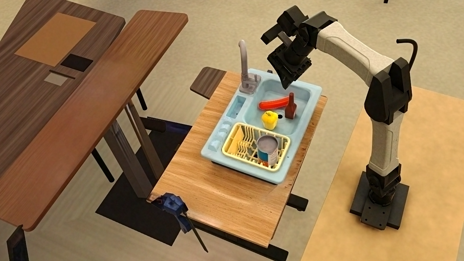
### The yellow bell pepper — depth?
That's 1.30 metres.

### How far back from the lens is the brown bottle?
It's 1.35 metres away.

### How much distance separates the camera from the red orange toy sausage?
Somewhere near 1.38 metres.

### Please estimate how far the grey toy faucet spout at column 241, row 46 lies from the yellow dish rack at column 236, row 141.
Straight line: 0.30 metres.

